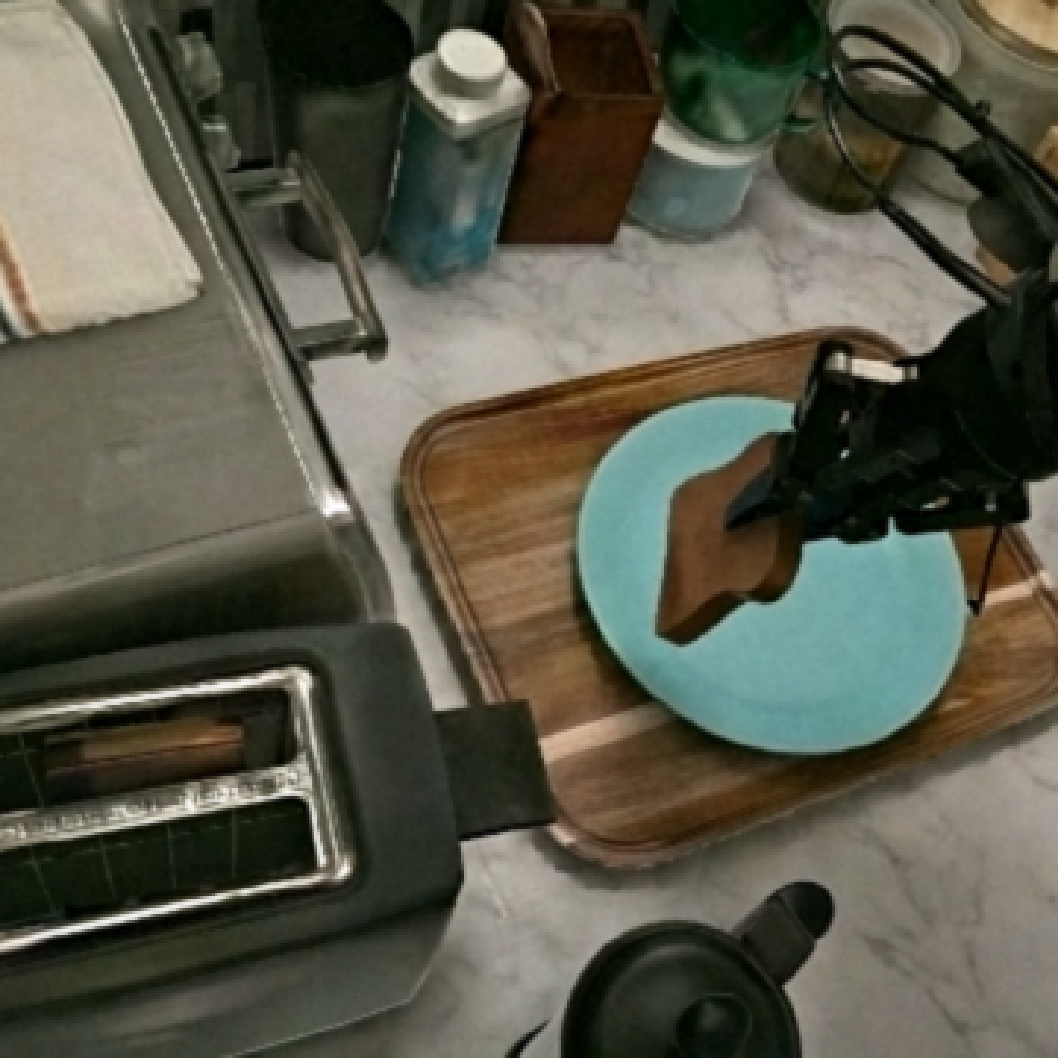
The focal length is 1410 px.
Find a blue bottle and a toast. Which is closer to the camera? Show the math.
Blue bottle: at (451, 171), depth ≈ 87.6 cm
Toast: at (700, 565), depth ≈ 68.8 cm
Depths: 68.8 < 87.6
Answer: toast
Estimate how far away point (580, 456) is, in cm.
90.5
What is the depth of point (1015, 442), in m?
0.548
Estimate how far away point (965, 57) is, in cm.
105.0
